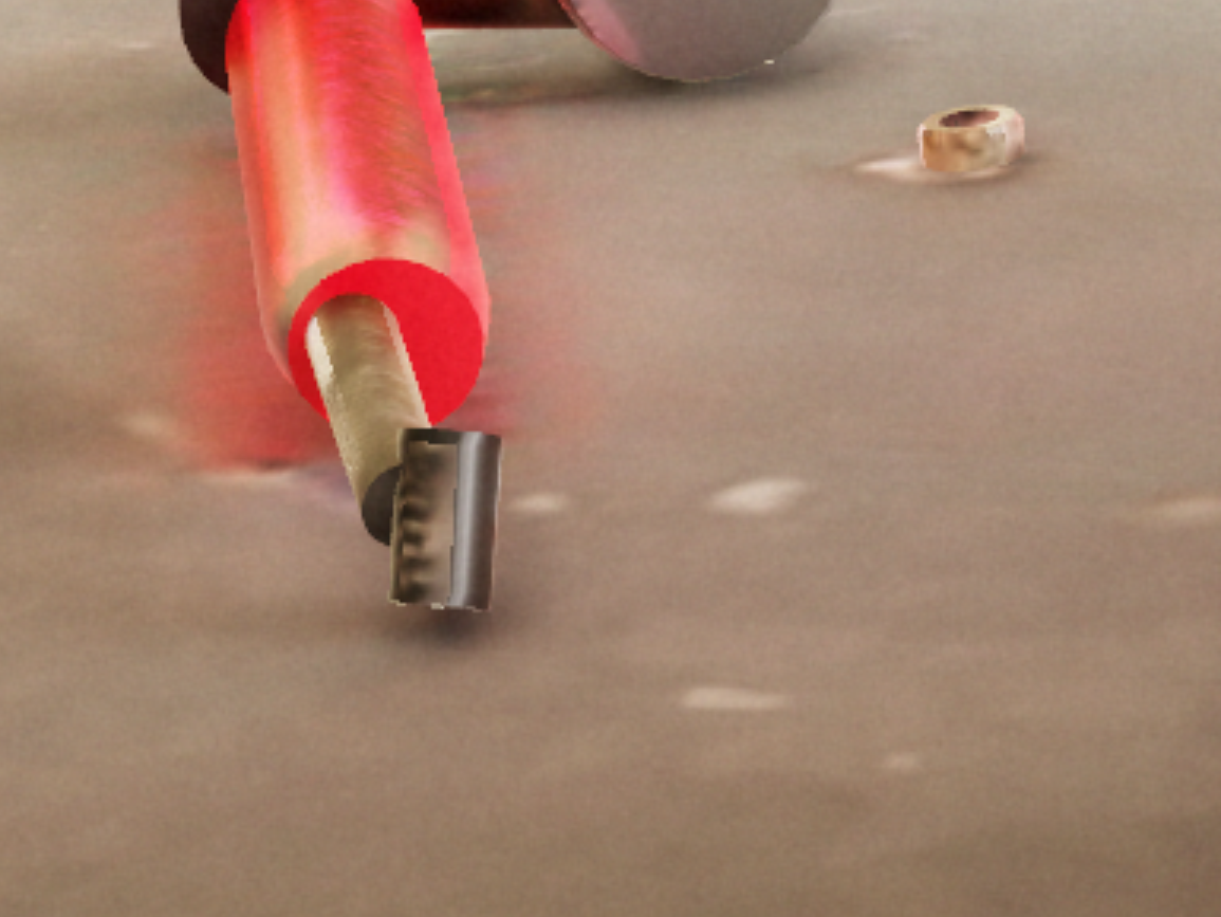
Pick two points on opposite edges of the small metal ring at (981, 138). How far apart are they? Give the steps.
Physical size ≈ 1.5 cm
Endpoints: (919, 138), (1024, 138)
Apparent size = 1024 - 919 = 105 px
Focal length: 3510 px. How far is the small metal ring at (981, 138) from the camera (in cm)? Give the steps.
Depth = focal length × physical size / apparent size = 3510 × 1.5 / 105 = 50.1 cm
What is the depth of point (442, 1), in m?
0.572
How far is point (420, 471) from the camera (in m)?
0.369
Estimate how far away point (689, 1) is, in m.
0.562
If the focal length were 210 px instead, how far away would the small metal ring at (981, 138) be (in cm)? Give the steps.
Depth = focal length × physical size / apparent size = 210 × 1.5 / 105 = 3.0 cm
